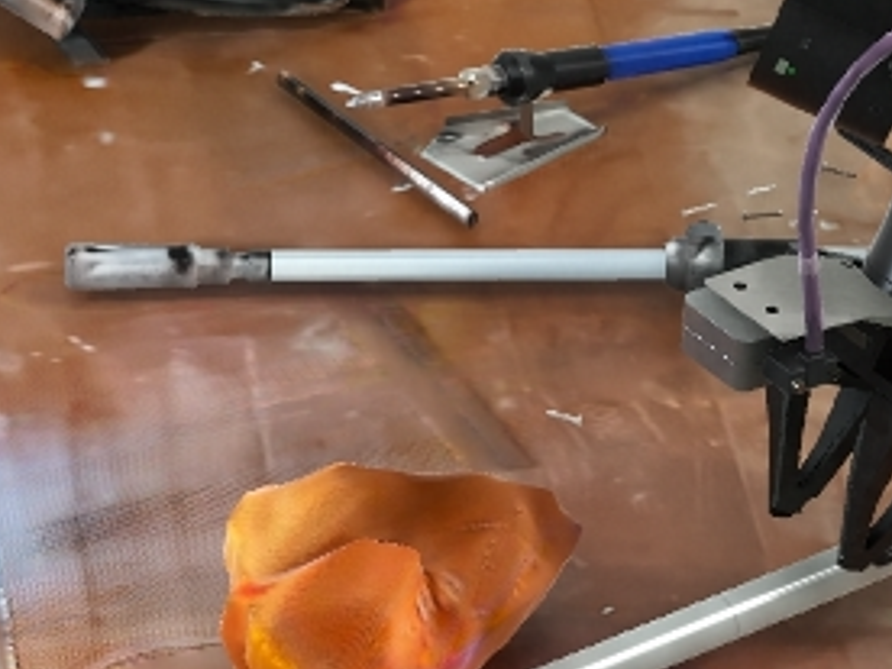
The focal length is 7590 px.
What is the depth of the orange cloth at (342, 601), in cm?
294.8
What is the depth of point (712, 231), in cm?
314.1
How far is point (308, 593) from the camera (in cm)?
287.4
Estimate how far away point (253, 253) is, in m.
3.140
